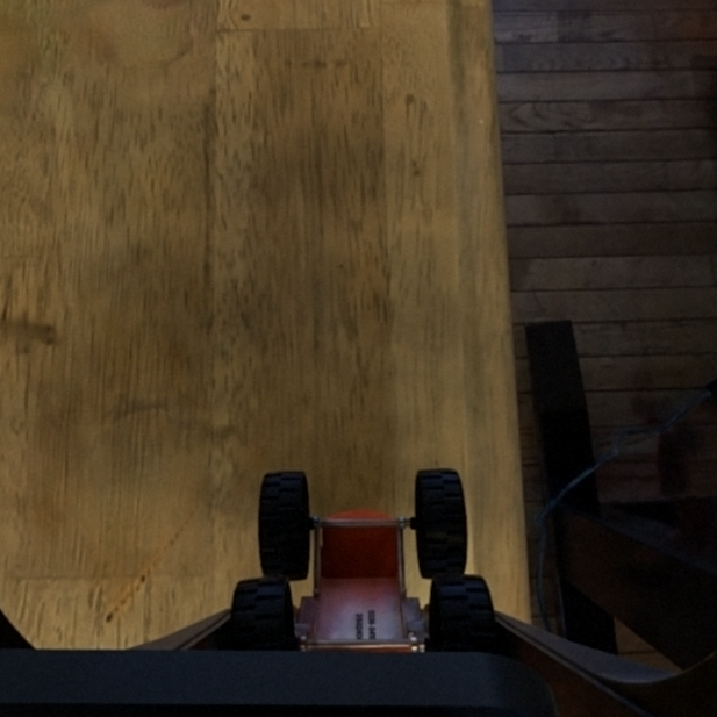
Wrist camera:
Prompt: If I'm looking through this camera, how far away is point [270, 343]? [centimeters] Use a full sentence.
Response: In camera coordinates, point [270, 343] has a depth of 24.6 centimetres.

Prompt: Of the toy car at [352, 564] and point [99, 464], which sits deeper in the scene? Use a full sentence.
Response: Of the toy car at [352, 564] and point [99, 464], the more distant from the viewpoint is point [99, 464].

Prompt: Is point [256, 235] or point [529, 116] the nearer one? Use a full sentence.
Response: Of point [256, 235] and point [529, 116], nearest the camera position is point [256, 235].

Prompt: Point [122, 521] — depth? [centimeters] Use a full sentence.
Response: Relative to the camera, point [122, 521] sits at a depth of 24.1 centimetres.

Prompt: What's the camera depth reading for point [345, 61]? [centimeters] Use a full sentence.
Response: Relative to the camera, point [345, 61] sits at a depth of 25.5 centimetres.

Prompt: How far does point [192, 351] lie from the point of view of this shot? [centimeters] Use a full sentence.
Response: From the lens, point [192, 351] is about 24.6 centimetres away.

